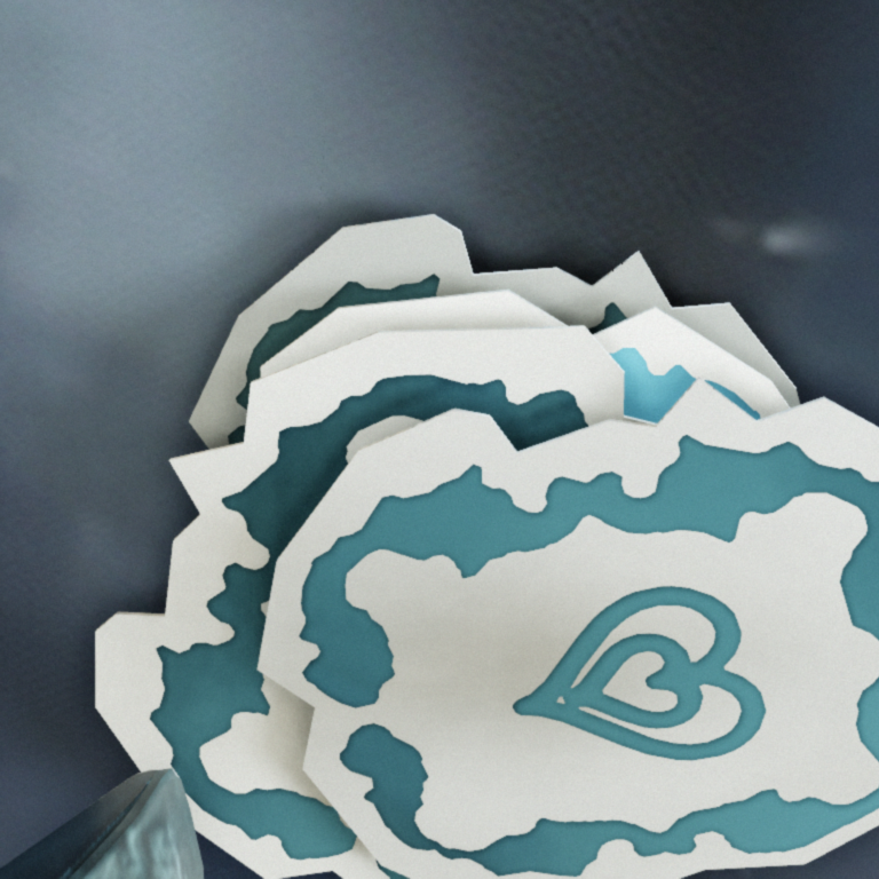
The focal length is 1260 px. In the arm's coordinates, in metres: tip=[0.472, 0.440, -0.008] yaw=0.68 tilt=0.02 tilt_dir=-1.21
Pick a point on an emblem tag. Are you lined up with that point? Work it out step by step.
Emblem tag: pixel (650, 698)
Going straight down, the gripper lands at: (619, 714)
Gap right in the picture ≈ 0.003 m
Gap up in the picture ≈ 0.002 m
Picture right, in the arm's axes = (cos(yaw), sin(yaw)) = (cos(0.68), sin(0.68)) = (0.778, 0.629)
Picture up, in the arm's axes = (-sin(yaw), cos(yaw)) = (-0.629, 0.778)
Move = gap right × picture right + gap up × picture up = 0.003 × (0.778, 0.629) + 0.002 × (-0.629, 0.778) = (0.001, 0.003) m
New position = tip + move = (0.472, 0.440) + (0.001, 0.003) = (0.473, 0.443) m
Length of the move = √(0.001² + 0.003²) = 0.003 m
Lined up (within 0.02 m)? 0.003 < 0.02, so yes
